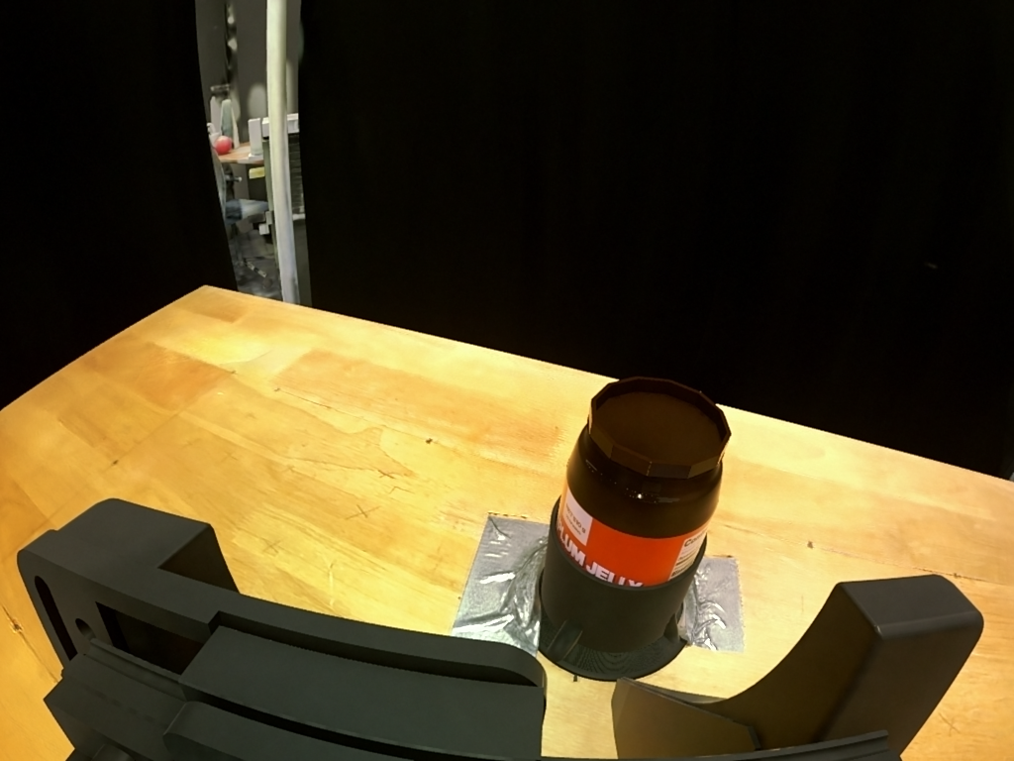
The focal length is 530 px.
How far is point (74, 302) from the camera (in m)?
0.50
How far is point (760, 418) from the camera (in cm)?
43.7
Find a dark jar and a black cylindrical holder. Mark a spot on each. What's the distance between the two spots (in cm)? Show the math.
Dark jar: pixel (624, 470), depth ~ 19.6 cm
Black cylindrical holder: pixel (549, 590), depth ~ 25.5 cm
Offset in the image plane ~ 7.7 cm
Depth offset = 25.5 - 19.6 = 5.9 cm
Total distance = sqrt(offset in the image plane**2 + depth offset**2) = sqrt(7.7**2 + 5.9**2) = 9.7 cm
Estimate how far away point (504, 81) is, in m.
0.60
